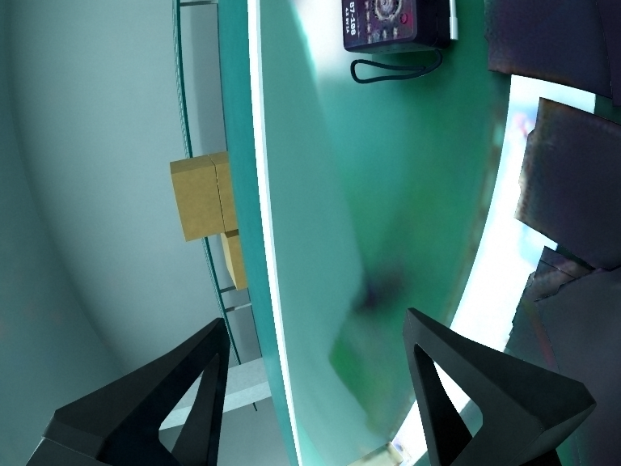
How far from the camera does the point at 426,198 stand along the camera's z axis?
0.204 metres

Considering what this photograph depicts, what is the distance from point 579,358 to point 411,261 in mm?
154

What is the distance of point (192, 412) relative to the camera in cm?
8.5

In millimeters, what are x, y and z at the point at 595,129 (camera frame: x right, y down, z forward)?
(117, -42, 76)

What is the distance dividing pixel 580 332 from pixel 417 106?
0.174m

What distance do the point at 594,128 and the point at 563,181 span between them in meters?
0.030

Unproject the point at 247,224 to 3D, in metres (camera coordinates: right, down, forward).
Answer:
(-0.169, -0.023, 0.774)

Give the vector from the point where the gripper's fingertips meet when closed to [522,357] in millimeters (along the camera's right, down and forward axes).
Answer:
(126, 38, 23)

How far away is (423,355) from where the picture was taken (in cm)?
9.8

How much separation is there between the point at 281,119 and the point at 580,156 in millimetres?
383

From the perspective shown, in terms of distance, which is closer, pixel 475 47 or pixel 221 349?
pixel 221 349

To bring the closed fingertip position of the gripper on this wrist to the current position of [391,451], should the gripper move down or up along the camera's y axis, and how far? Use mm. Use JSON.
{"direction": "down", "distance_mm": 253}

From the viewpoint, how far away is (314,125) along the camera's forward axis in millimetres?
327

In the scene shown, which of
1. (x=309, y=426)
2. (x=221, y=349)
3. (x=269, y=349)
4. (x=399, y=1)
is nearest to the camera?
(x=221, y=349)

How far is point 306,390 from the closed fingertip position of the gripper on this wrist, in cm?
68.7

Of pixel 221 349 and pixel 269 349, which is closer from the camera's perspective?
pixel 221 349

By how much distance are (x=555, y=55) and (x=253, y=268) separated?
2.716 feet

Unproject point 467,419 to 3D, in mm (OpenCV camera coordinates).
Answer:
(133, 157, 190)

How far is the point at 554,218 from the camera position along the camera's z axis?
107 mm

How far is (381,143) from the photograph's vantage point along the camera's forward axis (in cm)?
23.4

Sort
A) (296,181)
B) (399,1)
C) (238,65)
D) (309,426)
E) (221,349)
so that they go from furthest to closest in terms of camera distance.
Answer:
(309,426) > (238,65) > (296,181) > (399,1) > (221,349)

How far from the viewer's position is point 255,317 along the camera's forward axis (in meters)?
1.085

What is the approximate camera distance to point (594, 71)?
70 mm

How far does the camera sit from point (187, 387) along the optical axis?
0.234 feet

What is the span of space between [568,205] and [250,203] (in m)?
0.642

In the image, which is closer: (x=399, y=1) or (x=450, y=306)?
(x=399, y=1)

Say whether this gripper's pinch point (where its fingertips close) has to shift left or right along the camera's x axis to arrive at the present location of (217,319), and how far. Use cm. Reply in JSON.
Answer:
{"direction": "left", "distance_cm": 3.7}
